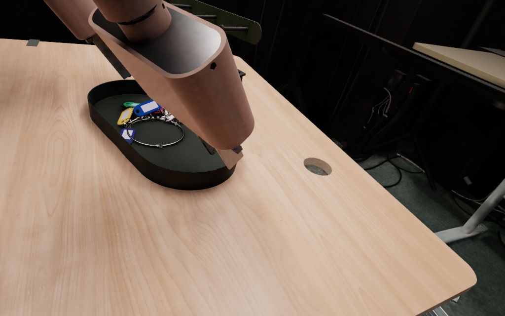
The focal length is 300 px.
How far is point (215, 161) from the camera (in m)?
0.460
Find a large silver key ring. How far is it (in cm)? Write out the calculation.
Pixel: (125, 115)
Opposite edges: (118, 118), (181, 127)
Apparent span = sqrt((181 - 118)^2 + (127 - 118)^2) = 64 px
Actual span ≈ 10.0 cm
Depth = focal length * actual span / apparent span = 300 * 10.0 / 64 = 46.9 cm
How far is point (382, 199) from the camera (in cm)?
47.6
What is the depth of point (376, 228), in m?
0.417
